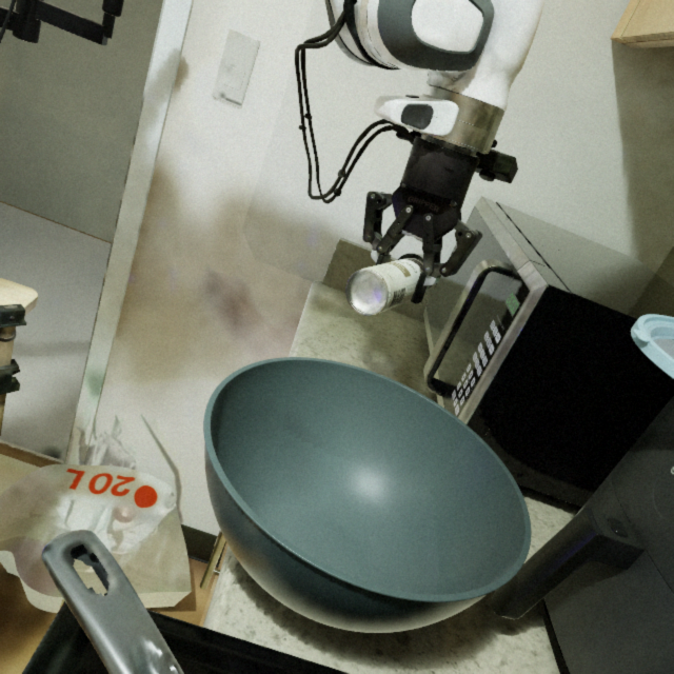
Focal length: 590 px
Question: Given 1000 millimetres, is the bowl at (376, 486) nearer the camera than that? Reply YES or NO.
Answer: YES

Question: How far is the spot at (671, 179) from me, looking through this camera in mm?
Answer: about 1080 millimetres

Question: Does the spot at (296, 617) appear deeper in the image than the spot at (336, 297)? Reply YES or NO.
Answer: NO

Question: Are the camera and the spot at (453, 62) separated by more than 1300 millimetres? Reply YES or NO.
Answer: NO

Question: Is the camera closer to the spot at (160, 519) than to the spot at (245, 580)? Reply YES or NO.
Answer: NO

